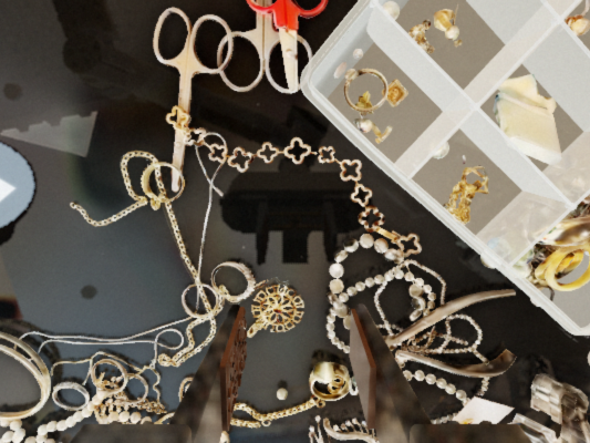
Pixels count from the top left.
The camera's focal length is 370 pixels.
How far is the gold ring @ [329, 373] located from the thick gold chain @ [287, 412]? 47 mm.
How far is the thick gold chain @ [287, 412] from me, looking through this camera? 252 mm.
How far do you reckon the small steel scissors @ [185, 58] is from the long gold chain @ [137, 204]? 84 mm.
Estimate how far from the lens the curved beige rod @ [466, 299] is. 226 mm.
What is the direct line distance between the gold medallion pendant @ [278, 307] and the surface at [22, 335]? 165 mm.
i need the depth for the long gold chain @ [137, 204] 214 mm.
